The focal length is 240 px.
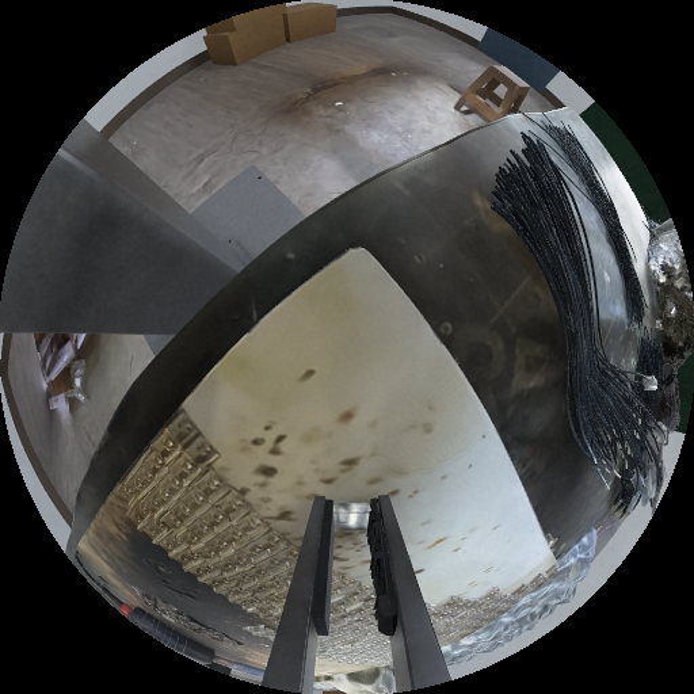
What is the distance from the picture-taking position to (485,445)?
0.305 ft

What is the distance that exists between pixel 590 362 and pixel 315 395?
170 millimetres

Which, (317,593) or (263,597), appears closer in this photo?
(317,593)

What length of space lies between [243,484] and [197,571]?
97 millimetres

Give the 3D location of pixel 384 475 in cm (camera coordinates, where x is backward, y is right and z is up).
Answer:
(-9.1, 1.6, -5.4)

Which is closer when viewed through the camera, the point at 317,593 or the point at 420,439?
the point at 317,593

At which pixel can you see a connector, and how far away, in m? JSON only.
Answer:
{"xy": [357, 522], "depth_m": 0.076}

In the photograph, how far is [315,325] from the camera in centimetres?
8.9

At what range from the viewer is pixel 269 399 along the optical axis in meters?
0.088

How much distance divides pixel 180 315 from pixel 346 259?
30.7 centimetres

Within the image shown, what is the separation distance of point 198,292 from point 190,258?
0.078 metres

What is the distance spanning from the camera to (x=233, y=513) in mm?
87

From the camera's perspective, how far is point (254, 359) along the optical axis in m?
0.088

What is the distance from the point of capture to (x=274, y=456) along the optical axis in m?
0.089

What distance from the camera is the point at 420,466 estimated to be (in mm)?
92

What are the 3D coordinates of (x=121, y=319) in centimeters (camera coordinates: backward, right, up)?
(-17.9, -24.5, 3.0)

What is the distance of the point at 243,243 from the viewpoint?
1.591 ft
